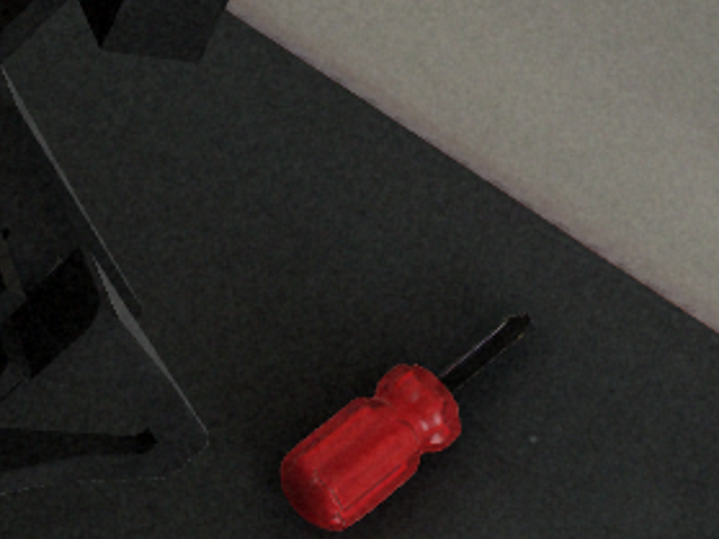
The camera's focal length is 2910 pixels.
1. Where along the depth axis is the stubby red screwdriver at 413,419, counting from the camera?
75.0 centimeters.
2. Say whether the spot at 645,352 sits closer to the lens than the spot at 106,326 does.
No.
3. Can you estimate how far the stubby red screwdriver at 413,419 is from the spot at 246,37?
14.2 centimeters.
